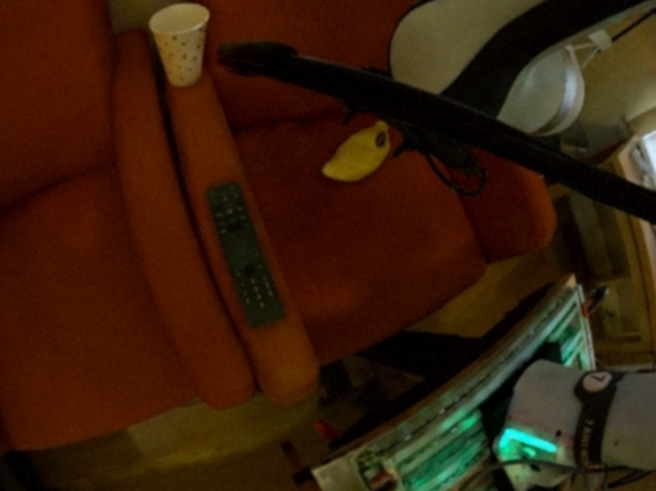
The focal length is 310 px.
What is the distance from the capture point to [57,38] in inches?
9.72

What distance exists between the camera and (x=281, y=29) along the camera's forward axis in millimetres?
420

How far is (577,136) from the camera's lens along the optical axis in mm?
1097

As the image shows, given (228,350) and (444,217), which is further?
(444,217)

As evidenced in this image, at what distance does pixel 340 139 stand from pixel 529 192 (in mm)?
452

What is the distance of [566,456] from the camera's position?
0.744ft

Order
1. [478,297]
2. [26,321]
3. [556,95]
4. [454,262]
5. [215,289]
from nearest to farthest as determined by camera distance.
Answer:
1. [556,95]
2. [215,289]
3. [26,321]
4. [454,262]
5. [478,297]

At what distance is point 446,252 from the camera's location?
70.4cm

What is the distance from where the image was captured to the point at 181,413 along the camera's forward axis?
0.880 meters

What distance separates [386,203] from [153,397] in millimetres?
626

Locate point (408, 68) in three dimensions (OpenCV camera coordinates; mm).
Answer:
(49, -105, 158)

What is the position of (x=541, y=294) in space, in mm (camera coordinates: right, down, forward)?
(411, 103, 493)

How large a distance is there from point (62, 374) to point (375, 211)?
0.732 metres

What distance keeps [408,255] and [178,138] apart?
20.16 inches

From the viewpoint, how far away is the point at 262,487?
0.909 m

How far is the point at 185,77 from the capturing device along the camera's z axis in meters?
0.386

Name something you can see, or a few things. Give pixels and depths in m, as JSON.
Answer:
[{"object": "yellow banana plush", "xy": [361, 149], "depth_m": 0.642}, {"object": "remote control", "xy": [250, 267], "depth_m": 0.343}, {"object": "white paper cup", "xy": [184, 60], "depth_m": 0.350}]

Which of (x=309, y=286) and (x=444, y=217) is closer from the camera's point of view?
(x=309, y=286)
